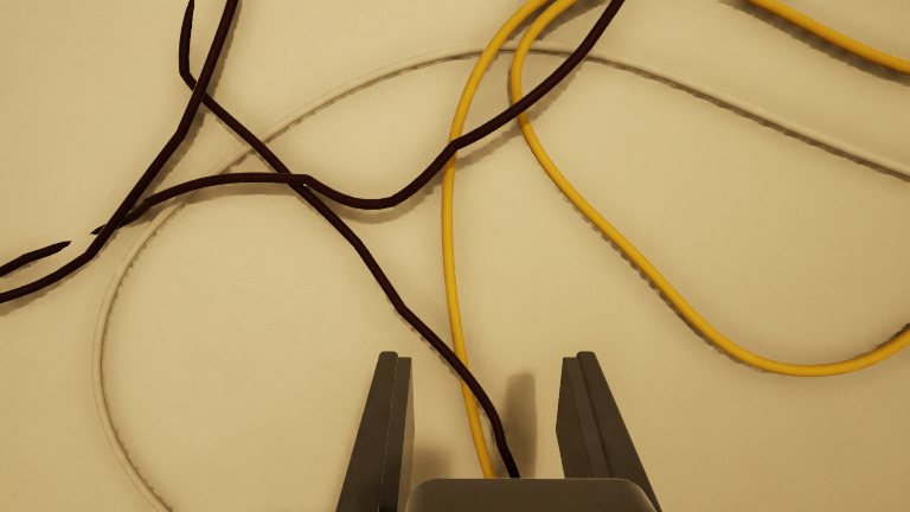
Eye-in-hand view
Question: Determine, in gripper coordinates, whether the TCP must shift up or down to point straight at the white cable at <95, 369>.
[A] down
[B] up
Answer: [A] down

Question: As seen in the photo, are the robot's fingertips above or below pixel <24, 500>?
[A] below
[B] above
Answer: [B] above

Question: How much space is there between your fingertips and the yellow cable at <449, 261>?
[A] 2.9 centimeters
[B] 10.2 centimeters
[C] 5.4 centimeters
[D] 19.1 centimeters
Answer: [C] 5.4 centimeters

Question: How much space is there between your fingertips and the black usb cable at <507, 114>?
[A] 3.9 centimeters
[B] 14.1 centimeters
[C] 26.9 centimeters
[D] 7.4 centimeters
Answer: [D] 7.4 centimeters

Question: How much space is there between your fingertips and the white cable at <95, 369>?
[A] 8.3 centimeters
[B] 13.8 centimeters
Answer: [B] 13.8 centimeters

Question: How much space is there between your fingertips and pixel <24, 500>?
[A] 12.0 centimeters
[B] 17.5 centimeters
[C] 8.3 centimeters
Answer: [B] 17.5 centimeters

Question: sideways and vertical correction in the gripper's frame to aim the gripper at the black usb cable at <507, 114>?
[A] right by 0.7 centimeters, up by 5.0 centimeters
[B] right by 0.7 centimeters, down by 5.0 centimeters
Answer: [A] right by 0.7 centimeters, up by 5.0 centimeters

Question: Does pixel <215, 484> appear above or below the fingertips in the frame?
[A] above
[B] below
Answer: [B] below

